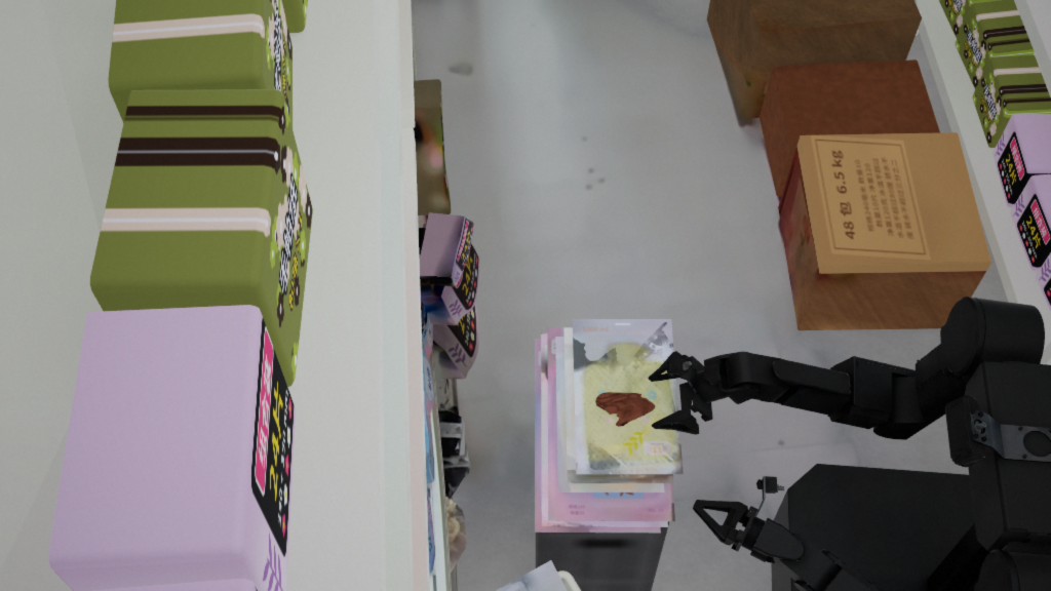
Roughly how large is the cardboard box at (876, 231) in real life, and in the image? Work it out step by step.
Physical size ≈ 48.3 cm
Opposite edges: (782, 233), (983, 229)
Size in pixels = √((983 - 782)² + (233 - 229)²) = 201 px
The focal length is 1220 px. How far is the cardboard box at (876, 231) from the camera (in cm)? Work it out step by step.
Distance from the camera = focal length × physical size / size in pixels = 1220 × 48.3 / 201 = 293.2 cm
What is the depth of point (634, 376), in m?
2.290
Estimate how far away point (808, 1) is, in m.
3.082
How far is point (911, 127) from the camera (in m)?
3.035
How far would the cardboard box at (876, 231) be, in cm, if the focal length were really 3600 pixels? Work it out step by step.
Distance from the camera = focal length × physical size / size in pixels = 3600 × 48.3 / 201 = 865.1 cm
